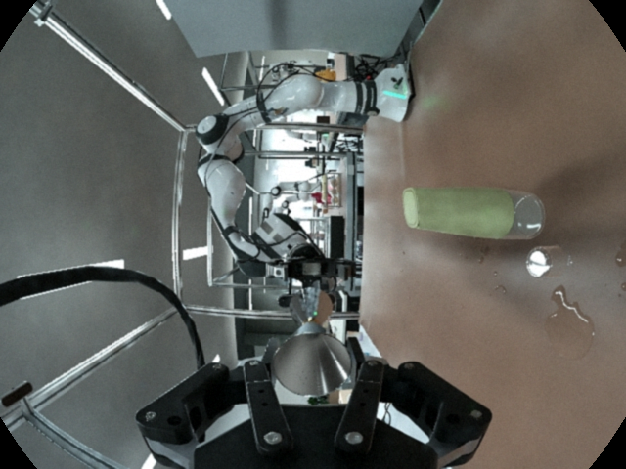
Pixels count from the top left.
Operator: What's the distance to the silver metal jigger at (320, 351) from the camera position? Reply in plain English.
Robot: Close to 17.4 cm.
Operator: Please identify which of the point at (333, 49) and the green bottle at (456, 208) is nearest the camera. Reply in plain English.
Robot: I'd say the green bottle at (456, 208).
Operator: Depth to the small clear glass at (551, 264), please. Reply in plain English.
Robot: I'd estimate 20.6 cm.
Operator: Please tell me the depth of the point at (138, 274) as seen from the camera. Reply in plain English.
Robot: 8.9 cm.
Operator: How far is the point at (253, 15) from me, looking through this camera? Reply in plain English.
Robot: 105.0 cm, roughly.
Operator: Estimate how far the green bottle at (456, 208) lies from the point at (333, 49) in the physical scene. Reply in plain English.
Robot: Approximately 171.3 cm.
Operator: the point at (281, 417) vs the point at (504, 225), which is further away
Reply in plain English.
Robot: The point at (504, 225) is more distant.
